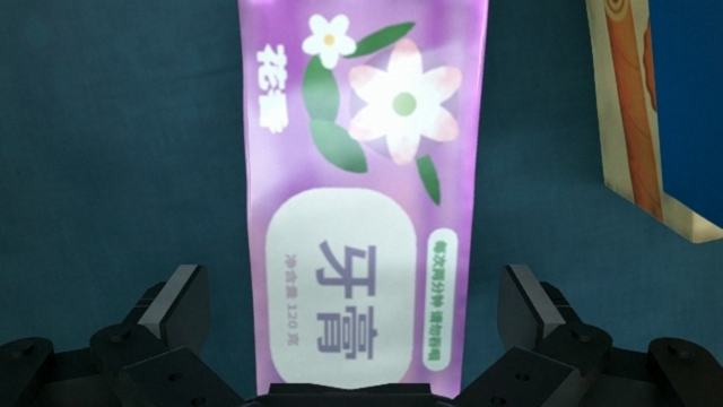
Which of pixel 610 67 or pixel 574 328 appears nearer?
pixel 574 328

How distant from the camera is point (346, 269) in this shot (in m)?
0.147

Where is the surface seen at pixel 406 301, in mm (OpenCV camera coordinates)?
(11, 25, 150)

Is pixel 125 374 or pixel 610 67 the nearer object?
pixel 125 374

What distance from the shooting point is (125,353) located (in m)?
0.122

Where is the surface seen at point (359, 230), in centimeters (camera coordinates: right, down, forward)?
(0.0, 0.6, 14.4)

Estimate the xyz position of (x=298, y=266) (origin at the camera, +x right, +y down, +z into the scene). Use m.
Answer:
(-0.016, 0.016, 0.147)

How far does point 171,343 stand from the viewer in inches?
5.49

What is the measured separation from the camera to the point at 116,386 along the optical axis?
11.4cm

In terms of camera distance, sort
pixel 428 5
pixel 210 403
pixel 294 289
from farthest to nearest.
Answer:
pixel 294 289
pixel 428 5
pixel 210 403

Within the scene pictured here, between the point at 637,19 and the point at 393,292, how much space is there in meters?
0.086

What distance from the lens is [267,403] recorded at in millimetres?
108

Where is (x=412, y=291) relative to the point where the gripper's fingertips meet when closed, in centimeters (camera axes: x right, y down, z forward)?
(1.5, -0.3, -3.1)

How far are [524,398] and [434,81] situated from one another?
0.070m

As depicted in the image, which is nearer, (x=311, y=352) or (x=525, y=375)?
(x=525, y=375)

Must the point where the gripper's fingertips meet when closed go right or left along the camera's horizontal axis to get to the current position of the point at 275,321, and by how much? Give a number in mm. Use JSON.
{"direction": "left", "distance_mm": 20}

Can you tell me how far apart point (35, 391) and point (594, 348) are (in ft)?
0.369

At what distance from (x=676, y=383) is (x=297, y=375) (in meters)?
0.089

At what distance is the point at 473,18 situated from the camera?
0.423ft

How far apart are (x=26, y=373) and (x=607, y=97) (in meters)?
0.156

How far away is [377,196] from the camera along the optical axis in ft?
0.464

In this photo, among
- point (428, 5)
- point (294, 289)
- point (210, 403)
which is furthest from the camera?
point (294, 289)

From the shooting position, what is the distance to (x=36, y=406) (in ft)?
0.396

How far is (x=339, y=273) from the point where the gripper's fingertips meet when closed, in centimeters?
3.4

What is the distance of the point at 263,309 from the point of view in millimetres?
151
